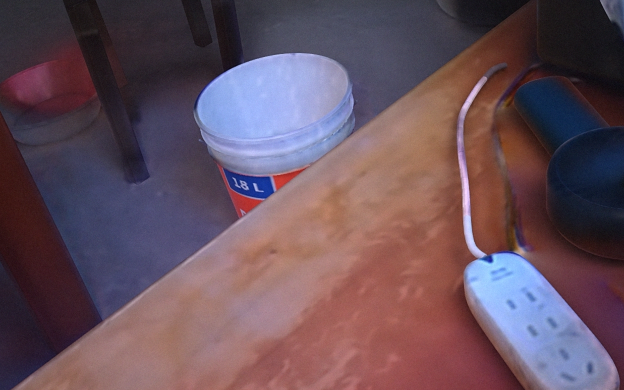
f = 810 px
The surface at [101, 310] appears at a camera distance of 5.1 ft.
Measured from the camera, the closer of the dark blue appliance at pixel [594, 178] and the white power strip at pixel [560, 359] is the white power strip.
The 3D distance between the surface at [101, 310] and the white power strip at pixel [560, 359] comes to 4.1 ft.
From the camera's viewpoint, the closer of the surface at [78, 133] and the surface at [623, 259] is the surface at [623, 259].
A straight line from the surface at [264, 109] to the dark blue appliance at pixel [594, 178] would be 3.9 ft long.
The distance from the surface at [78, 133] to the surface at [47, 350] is 2.5 ft.
